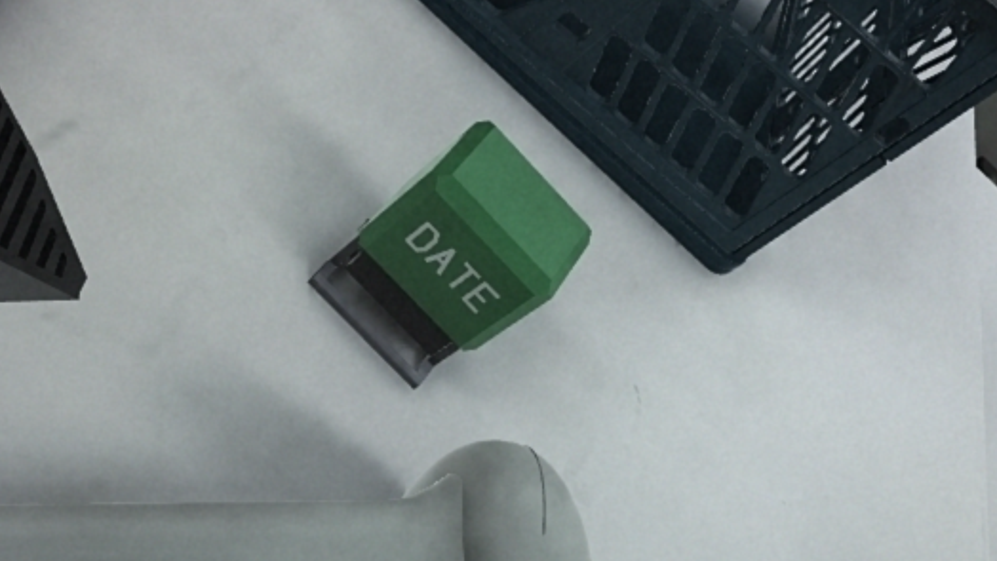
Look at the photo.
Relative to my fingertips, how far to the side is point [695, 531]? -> About 0.110 meters to the right.
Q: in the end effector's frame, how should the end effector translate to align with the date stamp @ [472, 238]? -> 0.052 meters to the right and 0.073 meters up, roughly.
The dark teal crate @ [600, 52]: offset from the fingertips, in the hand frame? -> 0.081 meters to the right, 0.160 meters up and 0.226 meters forward to reach the dark teal crate @ [600, 52].
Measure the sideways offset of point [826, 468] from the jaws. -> About 0.160 meters to the right.
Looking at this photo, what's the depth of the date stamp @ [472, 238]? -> 0.326 meters from the camera.
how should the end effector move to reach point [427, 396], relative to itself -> Shift 0.033 meters to the right, 0.039 meters up and 0.171 meters forward.
